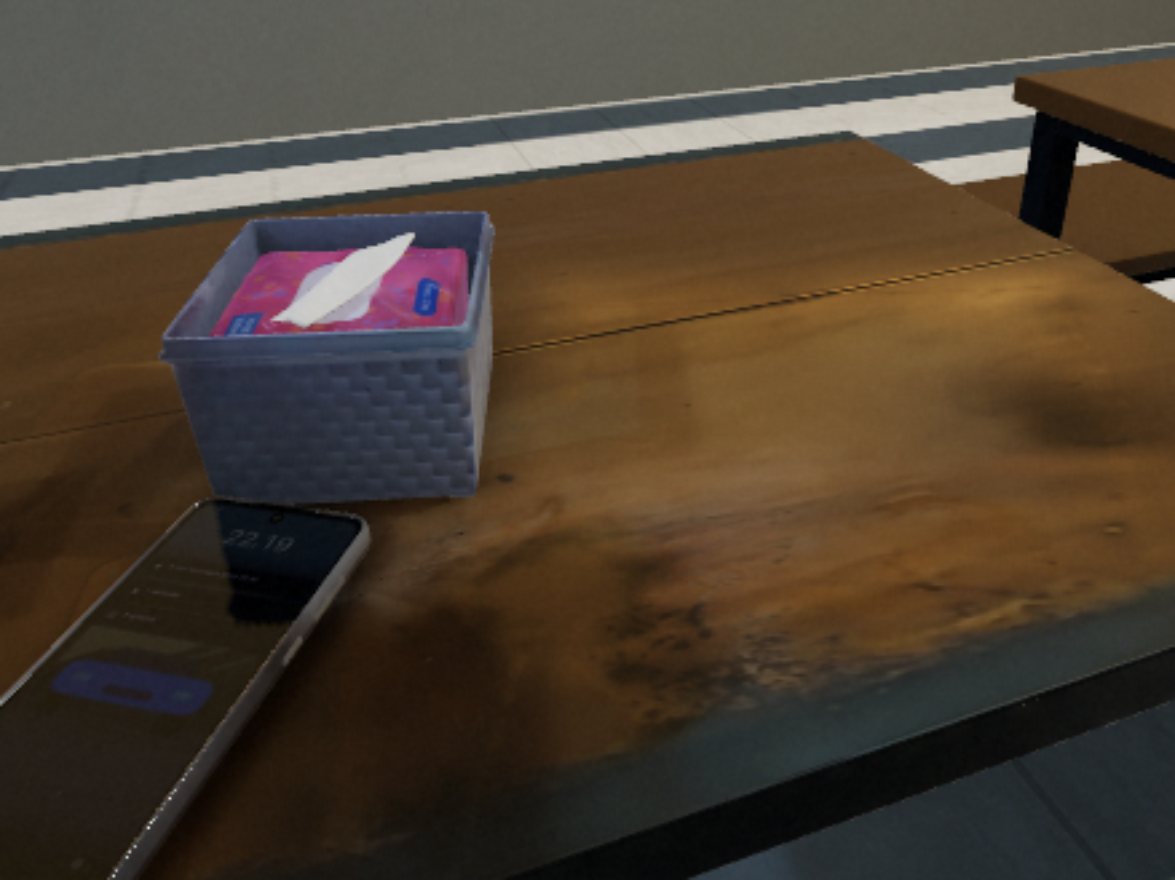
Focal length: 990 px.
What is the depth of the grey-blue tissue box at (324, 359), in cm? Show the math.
Real span ≈ 14.3 cm
Edge pixels: (171, 365), (491, 353)
Span in the image = √((491 − 171)² + (365 − 353)²) = 320 px
Distance = focal length × real span ÷ span in the image = 990 × 14.3 ÷ 320 = 44.2 cm
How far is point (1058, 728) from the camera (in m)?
0.36
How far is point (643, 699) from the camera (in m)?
0.34
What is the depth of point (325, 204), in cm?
77.0
